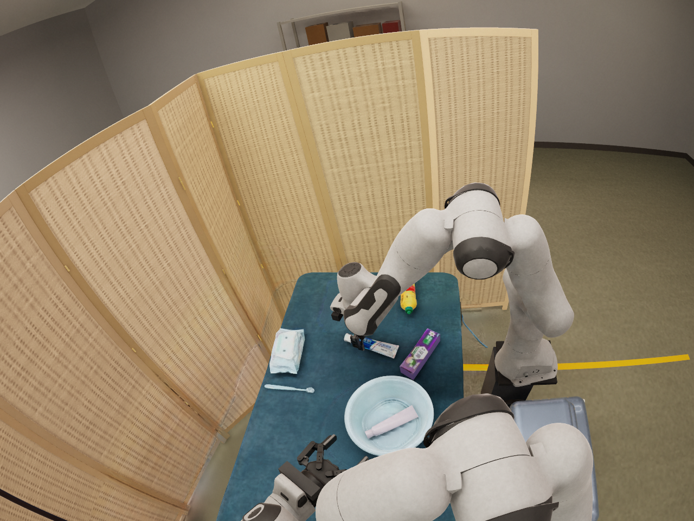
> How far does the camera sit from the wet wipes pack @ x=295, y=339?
1.25m
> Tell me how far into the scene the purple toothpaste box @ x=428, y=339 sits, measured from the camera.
1.17m
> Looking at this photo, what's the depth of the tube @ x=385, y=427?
0.98m
